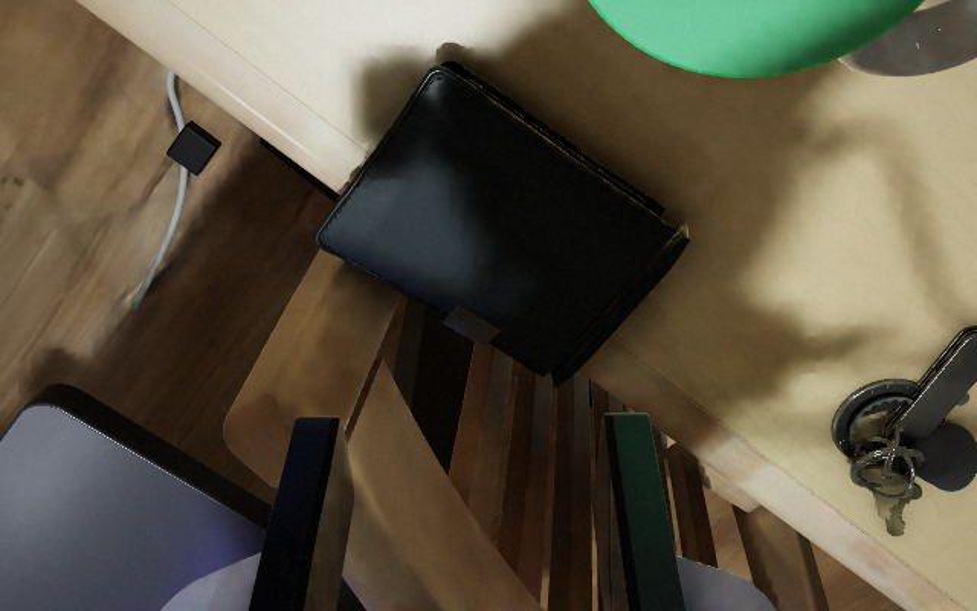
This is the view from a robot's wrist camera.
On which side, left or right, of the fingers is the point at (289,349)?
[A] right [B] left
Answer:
B
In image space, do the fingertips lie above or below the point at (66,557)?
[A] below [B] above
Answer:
B
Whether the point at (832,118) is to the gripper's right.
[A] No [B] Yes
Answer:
B
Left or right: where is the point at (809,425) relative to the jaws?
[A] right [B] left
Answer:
A
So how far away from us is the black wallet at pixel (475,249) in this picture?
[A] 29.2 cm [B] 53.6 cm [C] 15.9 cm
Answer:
A
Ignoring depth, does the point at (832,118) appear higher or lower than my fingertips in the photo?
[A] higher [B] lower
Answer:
A
